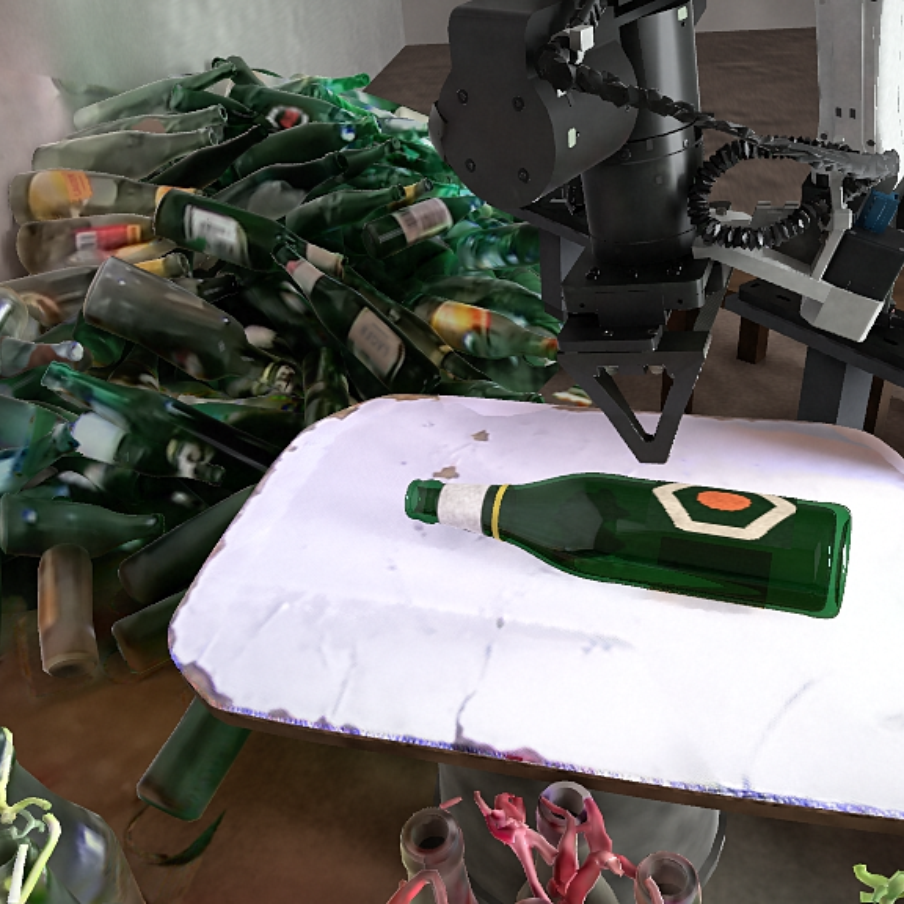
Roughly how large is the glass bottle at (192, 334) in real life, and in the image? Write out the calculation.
Physical span ≈ 24.8 cm
Endpoints: (91, 283), (288, 383)
Span in the image = √((288 - 91)² + (383 - 283)²) = 221 px
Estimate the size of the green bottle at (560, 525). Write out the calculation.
Physical span ≈ 26.6 cm
Endpoints: (405, 505), (849, 563)
Span in the image = √((849 - 405)² + (563 - 505)²) = 448 px
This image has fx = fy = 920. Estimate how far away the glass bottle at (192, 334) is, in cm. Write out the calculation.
Depth = focal length × physical span / span in the image = 920 × 24.8 / 221 = 103.2 cm
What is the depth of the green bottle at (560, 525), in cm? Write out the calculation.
Depth = focal length × physical span / span in the image = 920 × 26.6 / 448 = 54.6 cm
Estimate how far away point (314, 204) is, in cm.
123.2
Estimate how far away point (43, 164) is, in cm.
126.8
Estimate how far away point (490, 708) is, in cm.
49.2
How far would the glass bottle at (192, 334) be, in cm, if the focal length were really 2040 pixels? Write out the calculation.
Depth = focal length × physical span / span in the image = 2040 × 24.8 / 221 = 228.9 cm
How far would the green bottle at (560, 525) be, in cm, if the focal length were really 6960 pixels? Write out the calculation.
Depth = focal length × physical span / span in the image = 6960 × 26.6 / 448 = 413.2 cm
